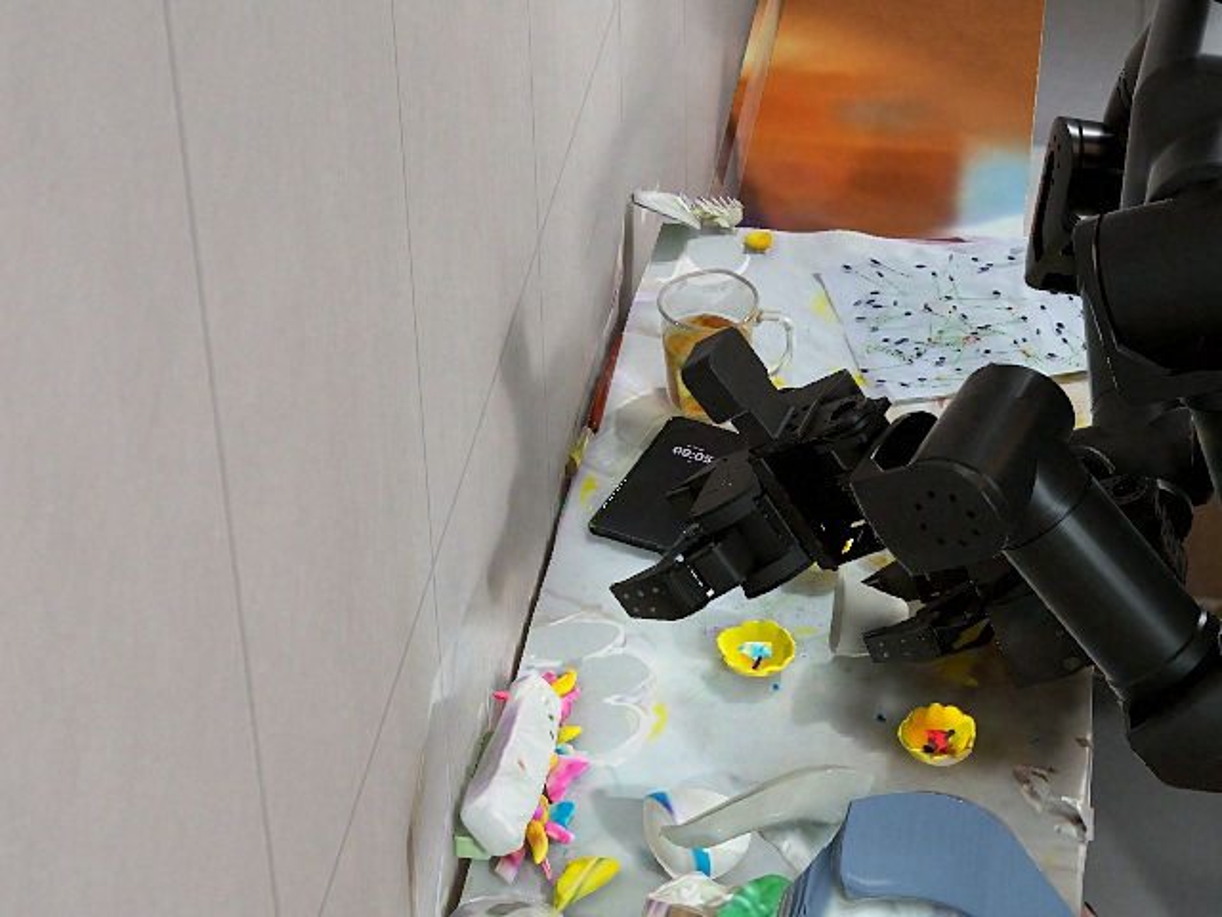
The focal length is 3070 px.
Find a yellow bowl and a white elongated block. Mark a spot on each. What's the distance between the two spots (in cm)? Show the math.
Yellow bowl: at (779, 646), depth ≈ 236.2 cm
White elongated block: at (489, 799), depth ≈ 215.8 cm
Offset across the image ≈ 23.5 cm
Depth offset = 236.2 − 215.8 = 20.4 cm
Distance = √(offset across the image² + depth offset²) = √(23.5² + 20.4²) = 31.1 cm
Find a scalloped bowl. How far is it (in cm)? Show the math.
Position in the image: (919, 717)
Edges: (899, 726), (973, 742)
Span in pixels = √((973 − 899)² + (742 − 726)²) = 76 px
Actual span ≈ 5.6 cm
Depth = focal length × actual span / span in pixels = 3070 × 5.6 / 76 = 226.2 cm
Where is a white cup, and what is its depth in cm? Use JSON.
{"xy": [873, 614], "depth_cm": 231.6}
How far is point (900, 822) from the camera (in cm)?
204.4
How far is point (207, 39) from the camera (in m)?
1.407
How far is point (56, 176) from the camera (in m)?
1.211
